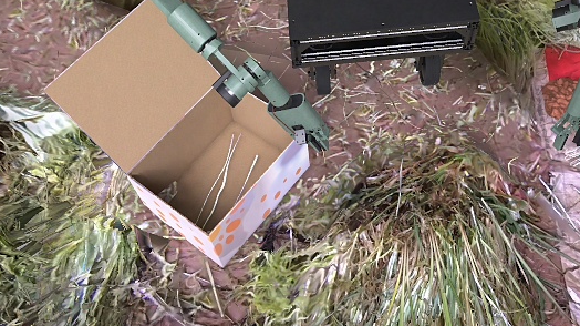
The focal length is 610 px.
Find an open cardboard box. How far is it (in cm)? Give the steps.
Location: (127, 113)
Opposite edges: (88, 49), (271, 212)
Span in the image = sqrt((271 - 88)^2 + (212 - 49)^2) = 245 px
Real span: about 70.2 cm
Distance from the camera = focal length * real span / span in the image = 610 * 70.2 / 245 = 174.8 cm
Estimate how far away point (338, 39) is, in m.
1.748
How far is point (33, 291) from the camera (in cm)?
179.1
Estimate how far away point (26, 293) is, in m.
1.794
